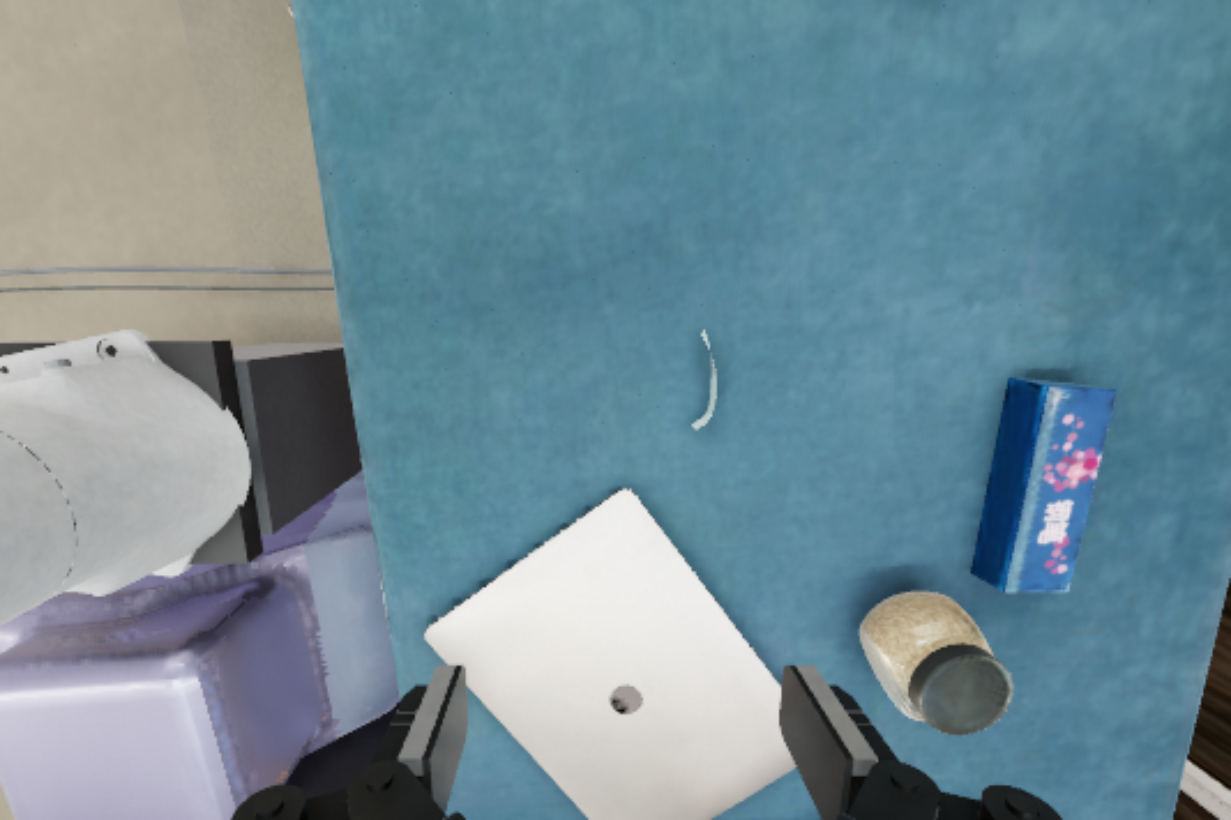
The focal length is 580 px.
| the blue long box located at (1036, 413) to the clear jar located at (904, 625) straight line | 180 mm |
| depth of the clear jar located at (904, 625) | 432 mm |
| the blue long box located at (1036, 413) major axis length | 161 mm |
